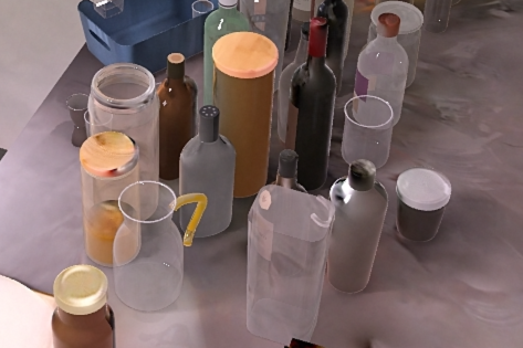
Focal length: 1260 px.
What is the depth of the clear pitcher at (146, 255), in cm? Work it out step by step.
Real size: about 19.6 cm
Endpoints: (132, 308), (166, 185)
Size in pixels = sqrt((166 - 132)^2 + (308 - 185)^2) = 128 px
Depth = focal length * real size / size in pixels = 1260 * 19.6 / 128 = 192.9 cm
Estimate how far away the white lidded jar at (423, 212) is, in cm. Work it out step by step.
Real size: about 11.7 cm
Endpoints: (423, 167), (423, 241)
Size in pixels = 241 - 167 = 74 px
Depth = focal length * real size / size in pixels = 1260 * 11.7 / 74 = 199.2 cm
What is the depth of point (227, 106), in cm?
194.7
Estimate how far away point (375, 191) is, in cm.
179.5
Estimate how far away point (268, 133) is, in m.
2.002
